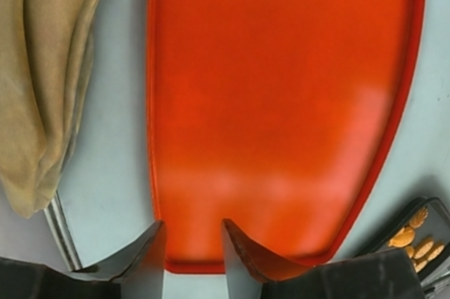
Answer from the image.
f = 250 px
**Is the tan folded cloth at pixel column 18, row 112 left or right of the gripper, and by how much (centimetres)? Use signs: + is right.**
-10.8

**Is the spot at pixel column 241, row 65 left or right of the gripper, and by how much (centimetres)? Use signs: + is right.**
3.6

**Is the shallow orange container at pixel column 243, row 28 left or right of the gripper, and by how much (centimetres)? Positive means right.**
3.6

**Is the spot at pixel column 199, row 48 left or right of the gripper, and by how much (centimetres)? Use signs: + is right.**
0.8

